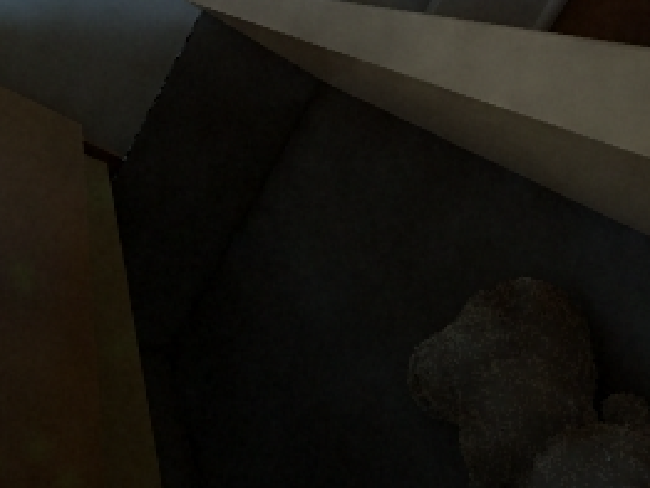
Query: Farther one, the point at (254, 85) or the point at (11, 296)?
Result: The point at (254, 85).
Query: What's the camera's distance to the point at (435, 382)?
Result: 371 mm.
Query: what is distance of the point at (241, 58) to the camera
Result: 772 mm.
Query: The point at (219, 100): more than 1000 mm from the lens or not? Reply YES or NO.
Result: NO.
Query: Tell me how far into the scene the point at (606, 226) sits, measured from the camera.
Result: 393 mm.
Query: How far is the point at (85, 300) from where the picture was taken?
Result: 377 mm.
